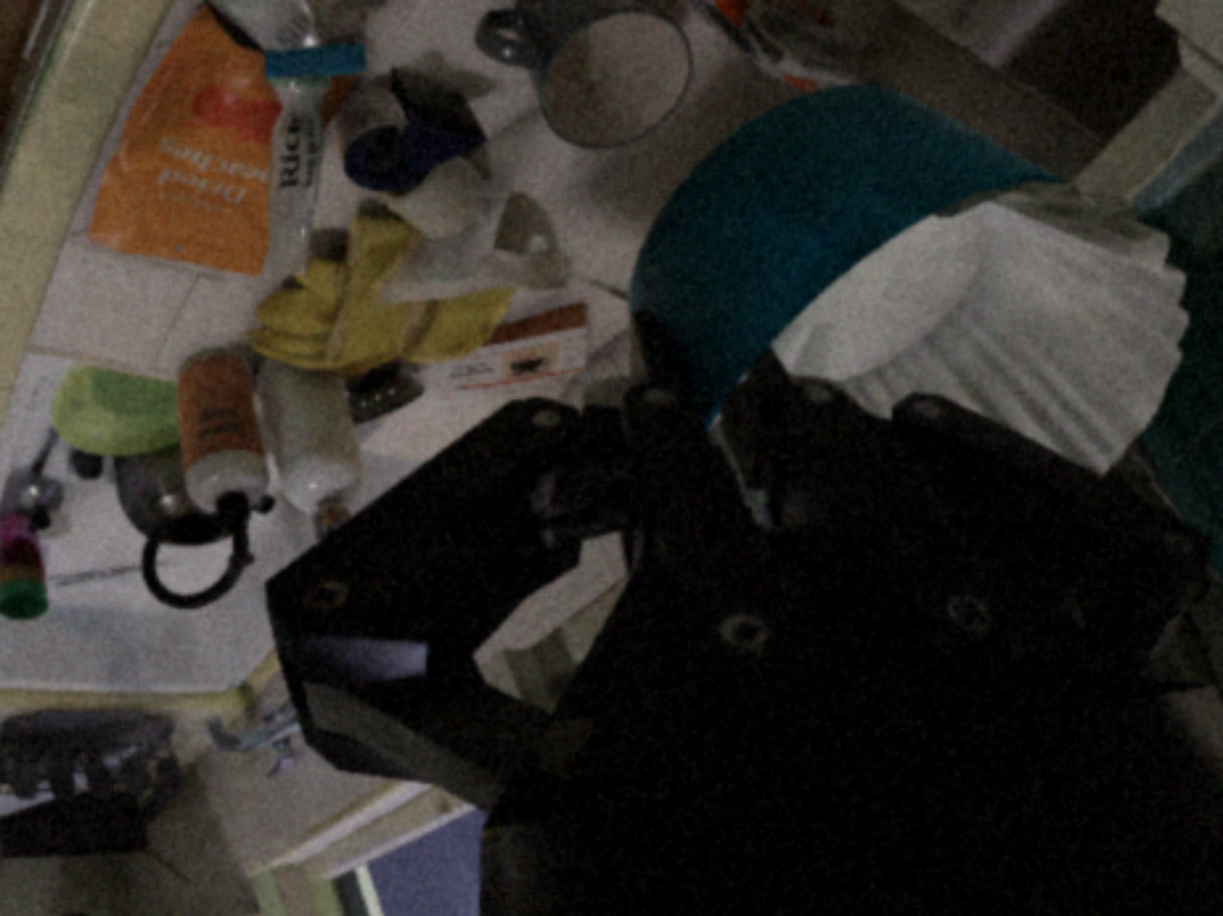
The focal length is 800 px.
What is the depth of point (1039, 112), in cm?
50.4
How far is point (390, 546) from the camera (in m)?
0.094
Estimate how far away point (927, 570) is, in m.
0.080
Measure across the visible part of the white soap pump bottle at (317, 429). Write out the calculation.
Real size ≈ 6.8 cm
Endpoints: (270, 441), (351, 421)
Size in pixels = √((351 − 270)² + (441 − 421)²) = 83 px
